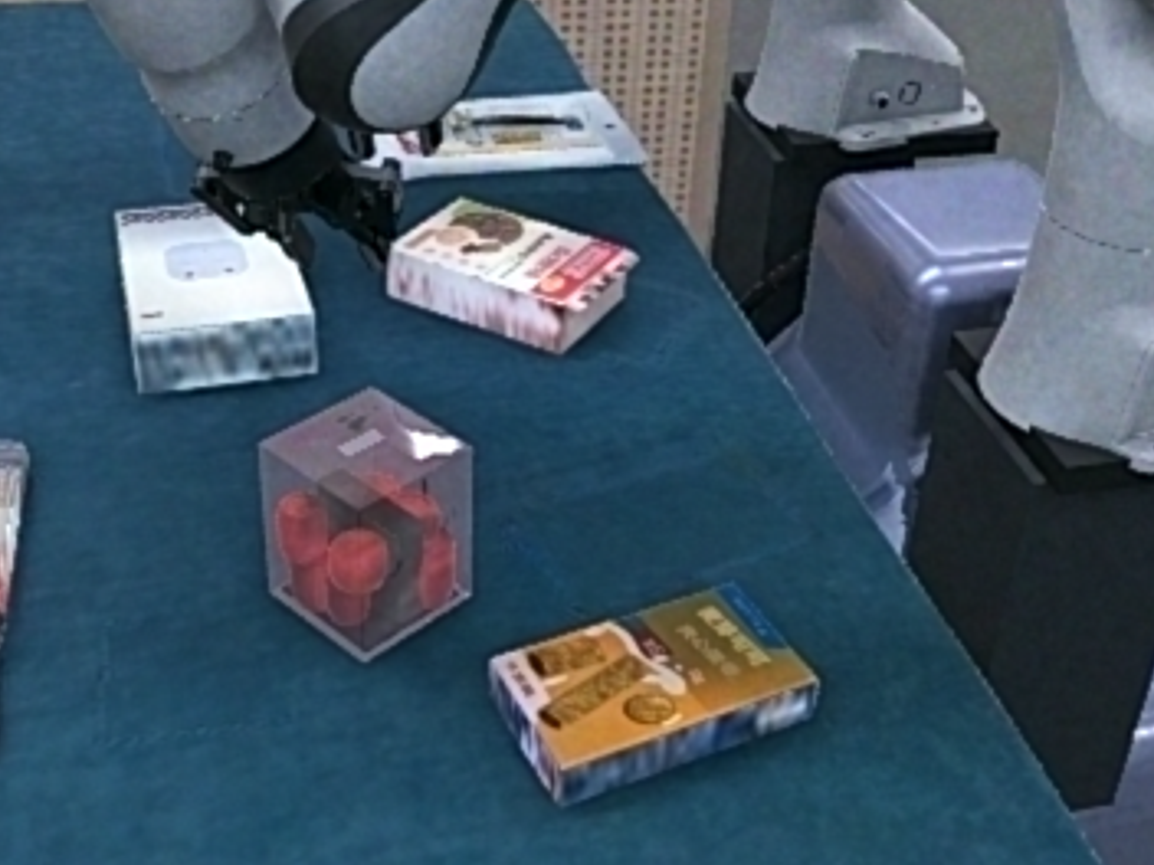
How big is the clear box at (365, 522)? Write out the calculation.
True size ≈ 15.0 cm
Opposite edges: (365, 390), (365, 661)
Size in pixels = 661 − 390 = 271 px
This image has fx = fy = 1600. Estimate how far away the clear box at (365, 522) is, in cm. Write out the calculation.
Depth = focal length × true size ÷ size in pixels = 1600 × 15.0 ÷ 271 = 88.6 cm
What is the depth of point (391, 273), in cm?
119.6
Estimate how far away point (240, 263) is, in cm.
114.2
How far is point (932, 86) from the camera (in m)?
1.471
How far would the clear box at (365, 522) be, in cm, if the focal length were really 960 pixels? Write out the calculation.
Depth = focal length × true size ÷ size in pixels = 960 × 15.0 ÷ 271 = 53.1 cm
